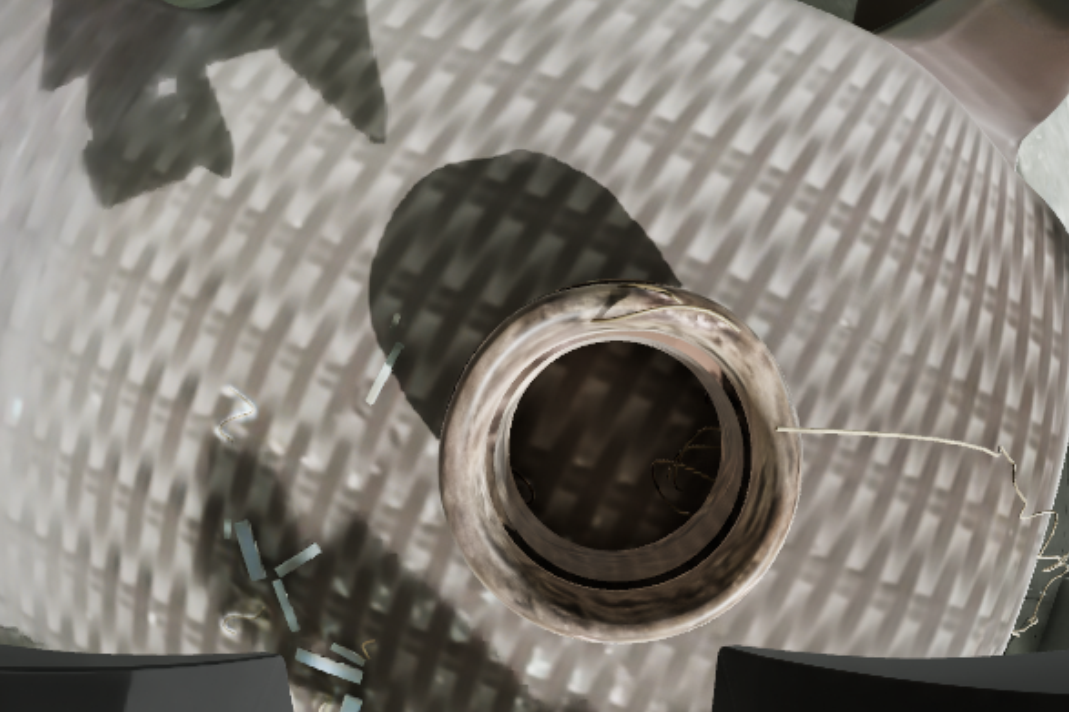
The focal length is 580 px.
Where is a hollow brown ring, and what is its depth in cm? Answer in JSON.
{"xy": [521, 547], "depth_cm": 16.0}
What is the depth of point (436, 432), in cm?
20.5
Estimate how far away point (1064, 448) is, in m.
0.191
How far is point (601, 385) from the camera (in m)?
0.204
